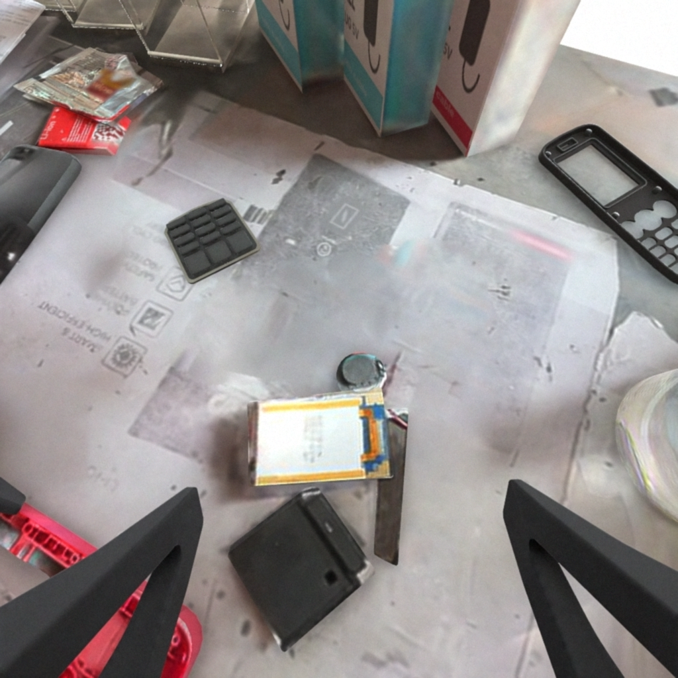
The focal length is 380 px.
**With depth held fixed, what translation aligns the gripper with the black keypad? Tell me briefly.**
Jog 0.076 m left and 0.064 m up.

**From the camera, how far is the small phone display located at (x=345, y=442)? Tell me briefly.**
About 0.167 m from the camera.

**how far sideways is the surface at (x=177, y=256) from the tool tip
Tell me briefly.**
That's 0.093 m left.

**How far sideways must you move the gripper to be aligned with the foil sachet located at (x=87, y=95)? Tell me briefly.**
That's 0.167 m left.

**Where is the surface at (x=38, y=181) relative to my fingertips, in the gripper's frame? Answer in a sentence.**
The gripper should go 0.180 m left, 0.086 m up and 0.153 m forward.

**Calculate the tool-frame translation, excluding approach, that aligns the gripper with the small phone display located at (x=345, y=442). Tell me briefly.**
You'd move 0.001 m left and 0.022 m down.

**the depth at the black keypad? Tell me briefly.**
I'd say 0.214 m.

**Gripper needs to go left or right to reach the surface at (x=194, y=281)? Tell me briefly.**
Going by the photo, left.

